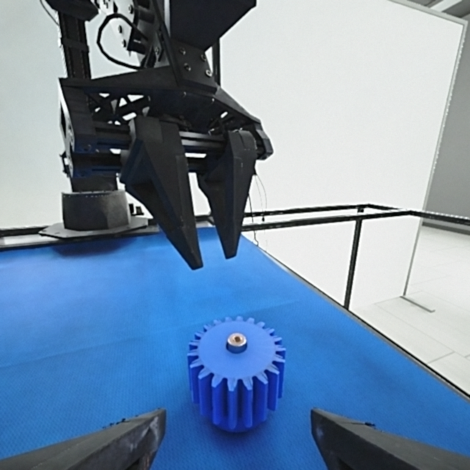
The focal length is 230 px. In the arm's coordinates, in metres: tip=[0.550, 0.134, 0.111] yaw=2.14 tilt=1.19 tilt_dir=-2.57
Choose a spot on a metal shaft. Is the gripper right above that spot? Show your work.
Metal shaft: pixel (234, 339)
Where the gripper would land: (238, 468)
Offset right in the picture ≈ -0.002 m
Offset up in the picture ≈ 0.043 m
Picture right, in the arm's axes = (cos(yaw), sin(yaw)) = (cos(2.14), sin(2.14)) = (-0.539, 0.842)
Picture up, in the arm's axes = (-sin(yaw), cos(yaw)) = (-0.842, -0.539)
Move = offset right × picture right + offset up × picture up = -0.002 × (-0.539, 0.842) + 0.043 × (-0.842, -0.539) = (-0.035, -0.025) m
Goal = tip + move = (0.550, 0.134) + (-0.035, -0.025) = (0.515, 0.109) m
Length of the move = √((-0.035)² + (-0.025)²) = 0.043 m
Lined up (within 0.02 m)? 0.043 ≥ 0.02, so no
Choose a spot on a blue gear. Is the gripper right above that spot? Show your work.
Blue gear: pixel (222, 393)
Where the gripper would land: (238, 468)
Offset right in the picture ≈ -0.009 m
Offset up in the picture ≈ 0.016 m
Picture right, in the arm's axes = (cos(yaw), sin(yaw)) = (cos(2.14), sin(2.14)) = (-0.539, 0.842)
Picture up, in the arm's axes = (-sin(yaw), cos(yaw)) = (-0.842, -0.539)
Move = offset right × picture right + offset up × picture up = -0.009 × (-0.539, 0.842) + 0.016 × (-0.842, -0.539) = (-0.009, -0.016) m
Goal = tip + move = (0.550, 0.134) + (-0.009, -0.016) = (0.541, 0.118) m
Length of the move = √((-0.009)² + (-0.016)²) = 0.018 m
Lined up (within 0.02 m)? 0.018 < 0.02, so yes
